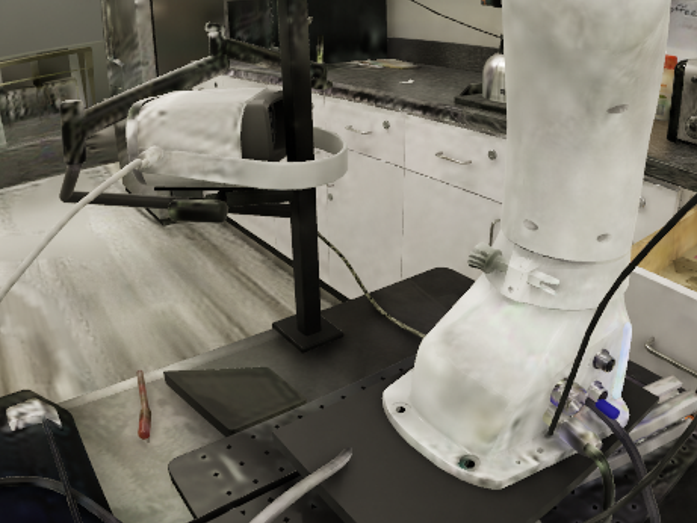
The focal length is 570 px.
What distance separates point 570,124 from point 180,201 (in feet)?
1.267

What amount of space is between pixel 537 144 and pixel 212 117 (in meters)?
0.310

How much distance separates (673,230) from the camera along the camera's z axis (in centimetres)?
87.5

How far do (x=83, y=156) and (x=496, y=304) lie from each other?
48.3 centimetres

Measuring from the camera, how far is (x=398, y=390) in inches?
18.51

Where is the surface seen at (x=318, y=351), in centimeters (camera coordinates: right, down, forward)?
(-3.4, 10.4, 65.3)

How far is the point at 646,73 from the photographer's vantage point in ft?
0.995

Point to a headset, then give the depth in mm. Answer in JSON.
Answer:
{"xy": [194, 150], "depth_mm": 529}

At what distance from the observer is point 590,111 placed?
32.6cm

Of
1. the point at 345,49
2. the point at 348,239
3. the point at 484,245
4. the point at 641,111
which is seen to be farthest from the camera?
the point at 345,49

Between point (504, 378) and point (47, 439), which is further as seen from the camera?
point (47, 439)

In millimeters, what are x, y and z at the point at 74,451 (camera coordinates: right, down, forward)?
(-231, 164, 427)

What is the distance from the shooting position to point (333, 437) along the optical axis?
16.87 inches

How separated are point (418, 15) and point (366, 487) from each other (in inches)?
85.04

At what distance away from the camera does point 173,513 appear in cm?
43.1

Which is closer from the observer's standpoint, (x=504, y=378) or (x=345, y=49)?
(x=504, y=378)

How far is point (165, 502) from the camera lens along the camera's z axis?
0.441 metres

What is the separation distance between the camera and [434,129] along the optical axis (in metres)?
1.458
